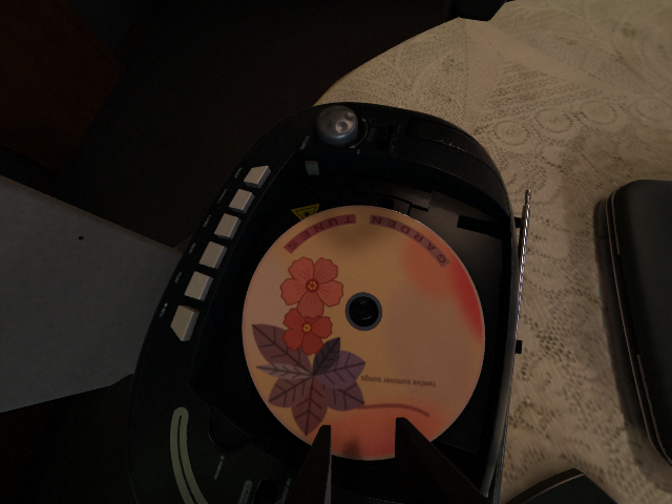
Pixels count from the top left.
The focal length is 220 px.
Judge whether the cd disc at (437, 308) lies more than 6 centimetres away from the camera.

yes

Give me the range from the camera to the point at (446, 54). Write numbers in words.

thirty-five centimetres

From where the camera sits, does the point at (578, 118) lie nearer than the point at (292, 214)?

no

Is the distance from the camera to the point at (65, 400) greater than the distance to the point at (333, 101)?

yes

Give me the depth of the point at (221, 474). Write numbers in words.

nine centimetres

How far is the point at (343, 148) from me, looking through this camera? Write numbers in words.

thirteen centimetres

